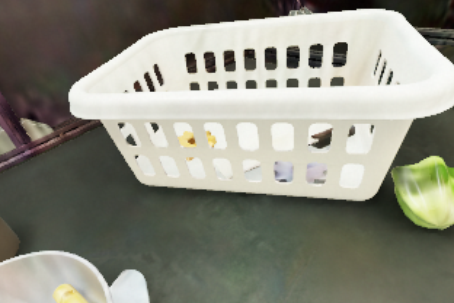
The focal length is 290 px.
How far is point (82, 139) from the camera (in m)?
0.401
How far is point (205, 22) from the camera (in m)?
0.511
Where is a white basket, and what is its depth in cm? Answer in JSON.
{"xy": [429, 83], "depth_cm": 15.2}
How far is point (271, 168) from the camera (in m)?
0.229
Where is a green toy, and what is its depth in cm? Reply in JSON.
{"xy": [435, 201], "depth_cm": 19.2}
